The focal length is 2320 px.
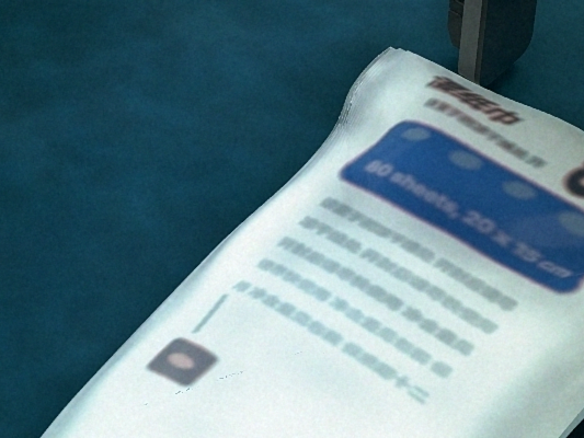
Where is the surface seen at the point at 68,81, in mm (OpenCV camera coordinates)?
(-56, -34, 577)

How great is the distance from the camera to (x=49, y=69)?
1.902 feet

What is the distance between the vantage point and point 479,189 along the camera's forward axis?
51.4 cm

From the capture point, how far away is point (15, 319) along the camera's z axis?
0.527m

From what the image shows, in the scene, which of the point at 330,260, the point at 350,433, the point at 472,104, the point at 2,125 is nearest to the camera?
the point at 350,433

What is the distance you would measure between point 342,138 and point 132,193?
0.054 m

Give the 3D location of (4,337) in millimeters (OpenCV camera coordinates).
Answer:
(-65, 27, 523)

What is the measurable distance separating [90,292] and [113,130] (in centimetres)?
5.2

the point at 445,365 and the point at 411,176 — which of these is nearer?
the point at 445,365

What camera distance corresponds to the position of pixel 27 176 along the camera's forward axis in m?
0.556

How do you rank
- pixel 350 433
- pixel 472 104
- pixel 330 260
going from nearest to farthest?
pixel 350 433 < pixel 330 260 < pixel 472 104

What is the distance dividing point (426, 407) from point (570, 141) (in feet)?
0.275

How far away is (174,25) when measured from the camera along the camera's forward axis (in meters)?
0.591

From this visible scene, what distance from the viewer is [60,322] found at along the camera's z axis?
20.71 inches

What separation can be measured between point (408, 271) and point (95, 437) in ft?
0.255

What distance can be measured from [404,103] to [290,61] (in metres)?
0.054

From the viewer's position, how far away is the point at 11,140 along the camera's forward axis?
1.849ft

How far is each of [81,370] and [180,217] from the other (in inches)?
1.98

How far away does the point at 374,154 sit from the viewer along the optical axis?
1.718ft

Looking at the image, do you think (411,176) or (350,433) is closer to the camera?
(350,433)

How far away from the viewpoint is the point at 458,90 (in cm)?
53.7

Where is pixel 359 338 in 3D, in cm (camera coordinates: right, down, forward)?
(1.4, 2.5, 48.5)

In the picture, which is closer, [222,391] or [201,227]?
[222,391]
